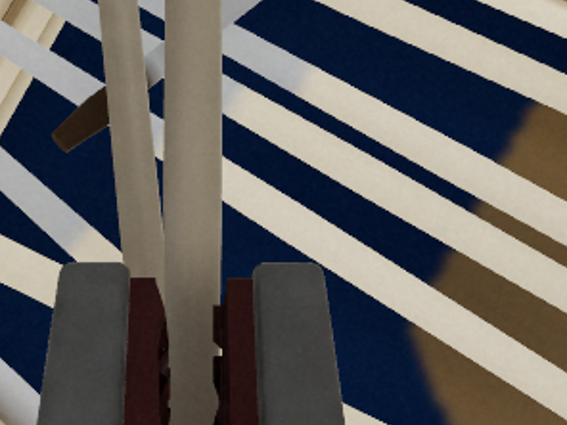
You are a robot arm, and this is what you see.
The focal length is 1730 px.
Could you check which is nearer to the camera, the long thin stick located at column 525, row 75 or the thin paint brush located at column 144, row 203?
thin paint brush
I'm trying to figure out if the point at column 299, row 108 or the point at column 90, row 408 is closer to the camera. Which?
point at column 90, row 408
Is the point at column 60, row 136 farther from the camera than the point at column 263, row 290, or is it the other way around?
point at column 60, row 136
Could you estimate how far the point at column 521, row 144 is from the camera, in centimeters? Leave out the unit.
23.4
